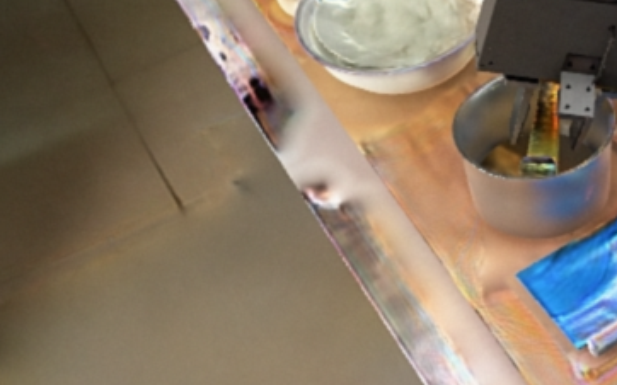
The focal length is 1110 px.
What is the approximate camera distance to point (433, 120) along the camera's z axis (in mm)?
1065

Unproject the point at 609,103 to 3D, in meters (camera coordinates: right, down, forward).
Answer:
(0.250, -0.075, 0.906)

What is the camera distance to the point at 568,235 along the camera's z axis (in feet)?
3.035

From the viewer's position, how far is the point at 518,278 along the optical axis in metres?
0.903

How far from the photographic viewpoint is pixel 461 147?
913 mm

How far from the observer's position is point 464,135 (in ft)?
3.123

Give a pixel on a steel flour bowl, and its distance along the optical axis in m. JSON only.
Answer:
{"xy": [423, 22], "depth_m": 1.128}

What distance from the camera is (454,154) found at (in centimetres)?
102.6

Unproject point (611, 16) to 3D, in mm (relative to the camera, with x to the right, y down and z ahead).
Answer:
(221, -129, 798)

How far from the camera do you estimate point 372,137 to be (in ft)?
3.505

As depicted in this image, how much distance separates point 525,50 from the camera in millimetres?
831
